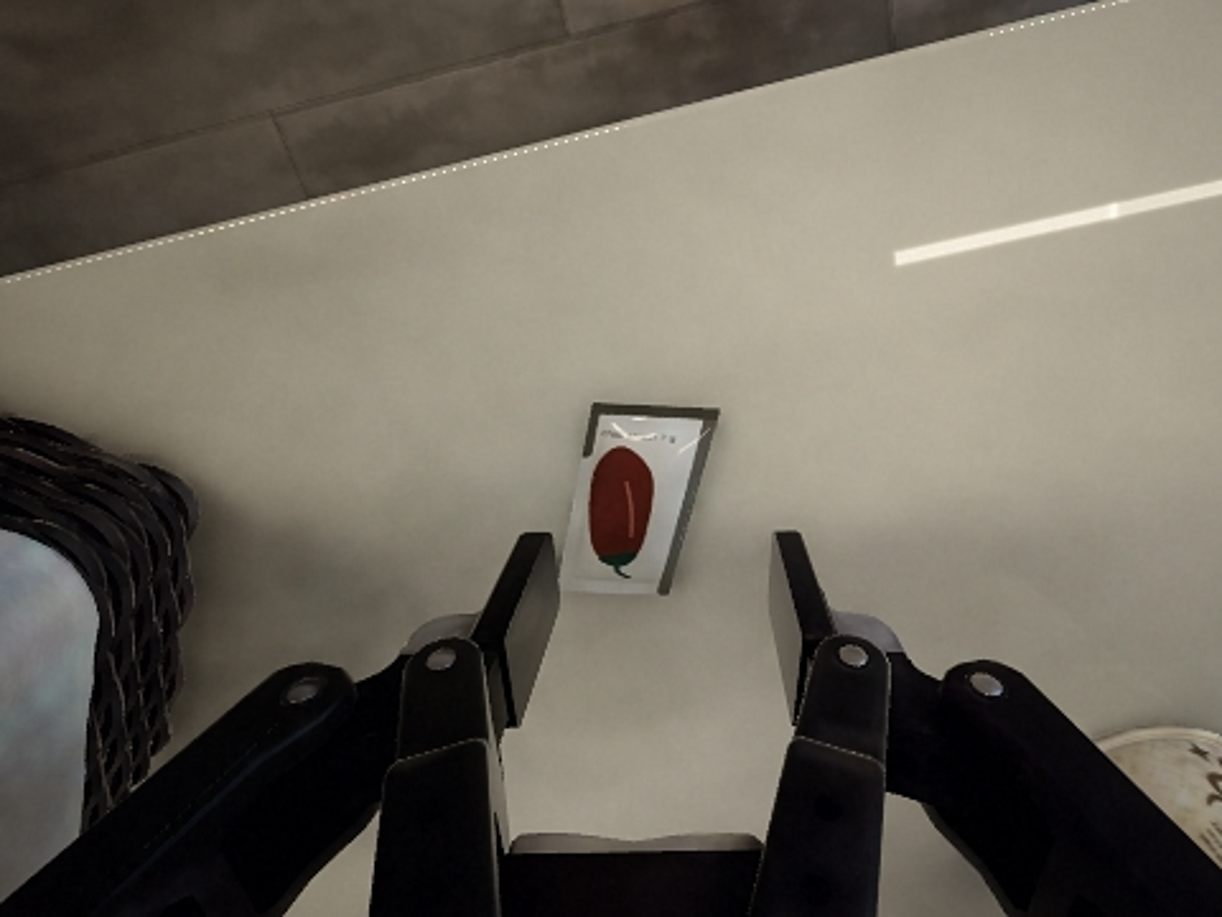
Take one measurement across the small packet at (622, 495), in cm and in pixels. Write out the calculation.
Real span ≈ 3.5 cm
Opposite edges: (575, 486), (691, 509)
Span in the image = sqrt((691 - 575)^2 + (509 - 486)^2) = 118 px
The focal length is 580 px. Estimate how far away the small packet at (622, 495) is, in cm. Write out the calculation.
Depth = focal length * real span / span in the image = 580 * 3.5 / 118 = 17.2 cm
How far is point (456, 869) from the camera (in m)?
0.060
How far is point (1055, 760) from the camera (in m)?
0.076
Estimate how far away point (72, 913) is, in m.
0.060
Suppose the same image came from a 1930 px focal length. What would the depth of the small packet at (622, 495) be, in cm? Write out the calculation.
Depth = focal length * real span / span in the image = 1930 * 3.5 / 118 = 57.2 cm
